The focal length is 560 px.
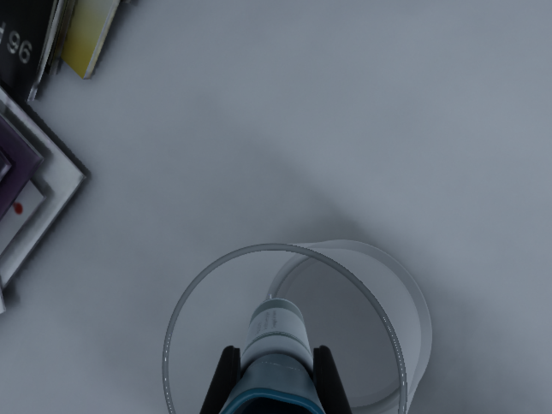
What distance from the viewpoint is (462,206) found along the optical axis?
0.245 m

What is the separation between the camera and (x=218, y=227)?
28.8 centimetres

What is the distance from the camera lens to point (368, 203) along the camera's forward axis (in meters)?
0.260

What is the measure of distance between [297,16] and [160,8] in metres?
0.082

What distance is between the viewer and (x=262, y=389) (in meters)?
0.078

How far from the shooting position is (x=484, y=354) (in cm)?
24.1

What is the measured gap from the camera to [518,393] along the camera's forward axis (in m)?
0.236

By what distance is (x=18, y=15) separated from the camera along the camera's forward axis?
31.5 cm

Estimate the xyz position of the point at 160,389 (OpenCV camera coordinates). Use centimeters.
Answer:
(-5.9, 9.3, 29.8)

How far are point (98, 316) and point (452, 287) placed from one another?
18.7 cm

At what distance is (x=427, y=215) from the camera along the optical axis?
0.822ft

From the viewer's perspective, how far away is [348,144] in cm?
26.4

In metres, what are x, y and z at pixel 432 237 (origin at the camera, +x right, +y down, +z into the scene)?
(0.069, 0.013, 0.250)

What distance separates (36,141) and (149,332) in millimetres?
124

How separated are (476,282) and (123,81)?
0.692 feet

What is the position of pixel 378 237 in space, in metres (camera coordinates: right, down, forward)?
(0.047, 0.013, 0.258)
